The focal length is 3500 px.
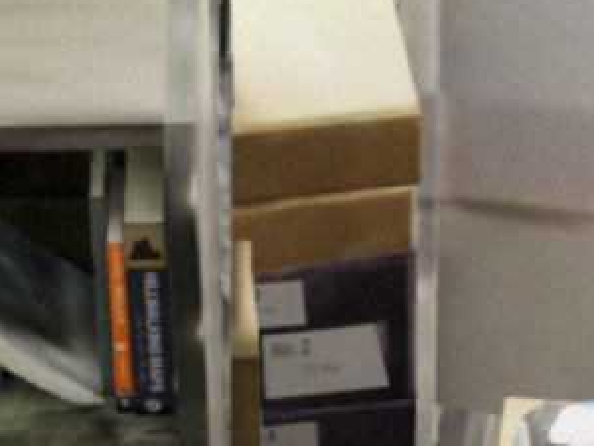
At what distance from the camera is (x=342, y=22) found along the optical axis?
14.099ft

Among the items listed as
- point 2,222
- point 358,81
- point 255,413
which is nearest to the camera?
point 2,222

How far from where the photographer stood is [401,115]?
4150 mm

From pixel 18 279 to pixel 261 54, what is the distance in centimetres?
116.7

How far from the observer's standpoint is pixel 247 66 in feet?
13.88

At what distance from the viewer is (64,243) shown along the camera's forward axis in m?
3.29

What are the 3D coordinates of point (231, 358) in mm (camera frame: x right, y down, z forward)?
(-72, 150, 3884)

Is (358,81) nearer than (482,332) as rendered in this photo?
Yes

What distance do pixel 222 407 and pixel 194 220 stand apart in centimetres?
56.9

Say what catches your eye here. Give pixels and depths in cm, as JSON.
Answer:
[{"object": "brown carton", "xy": [387, 231], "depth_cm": 424.4}]

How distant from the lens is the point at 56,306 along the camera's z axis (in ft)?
10.32

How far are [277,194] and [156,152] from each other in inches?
45.59

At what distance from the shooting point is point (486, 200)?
4.80 metres

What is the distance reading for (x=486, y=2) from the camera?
4.59 m

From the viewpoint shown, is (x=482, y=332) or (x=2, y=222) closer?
(x=2, y=222)

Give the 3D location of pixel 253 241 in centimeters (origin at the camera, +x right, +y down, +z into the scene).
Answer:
(-5.2, 2.3, 421.4)

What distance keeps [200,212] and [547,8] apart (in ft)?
5.70

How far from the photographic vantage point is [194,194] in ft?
9.43
